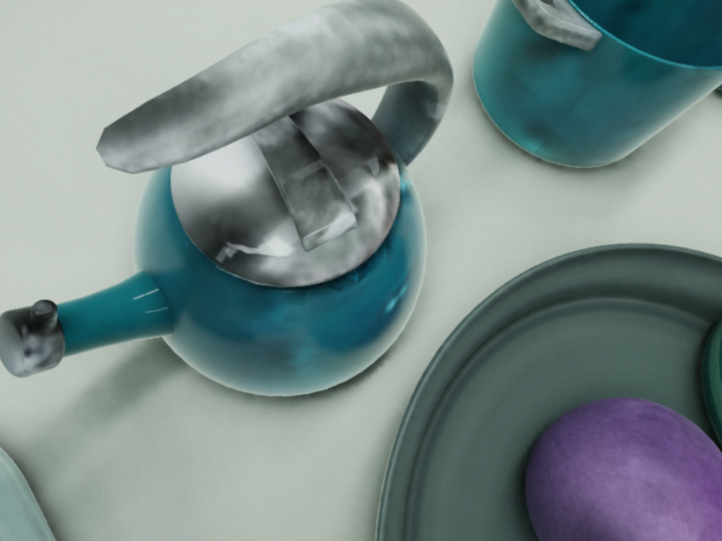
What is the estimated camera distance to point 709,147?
0.292 m

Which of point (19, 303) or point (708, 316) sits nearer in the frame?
point (19, 303)

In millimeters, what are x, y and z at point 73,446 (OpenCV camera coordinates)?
(-110, 68, 187)

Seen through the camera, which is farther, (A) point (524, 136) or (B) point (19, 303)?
(A) point (524, 136)

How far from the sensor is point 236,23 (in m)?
0.265

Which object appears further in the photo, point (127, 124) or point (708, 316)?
point (708, 316)

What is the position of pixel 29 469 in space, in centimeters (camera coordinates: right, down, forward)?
(-12.4, 7.5, 18.2)

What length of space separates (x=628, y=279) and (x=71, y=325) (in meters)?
0.224

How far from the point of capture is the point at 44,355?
134 mm

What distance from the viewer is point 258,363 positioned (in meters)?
0.165

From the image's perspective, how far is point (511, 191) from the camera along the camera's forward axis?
0.848 feet

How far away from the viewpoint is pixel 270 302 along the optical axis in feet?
0.482

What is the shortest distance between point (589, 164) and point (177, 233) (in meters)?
0.214

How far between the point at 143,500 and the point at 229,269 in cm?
10.8

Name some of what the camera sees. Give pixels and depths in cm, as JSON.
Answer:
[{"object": "teal kettle", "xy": [161, 294], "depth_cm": 16.2}]

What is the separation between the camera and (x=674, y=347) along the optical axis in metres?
0.236

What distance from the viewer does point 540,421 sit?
0.700 feet

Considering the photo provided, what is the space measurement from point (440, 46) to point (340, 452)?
0.510 ft
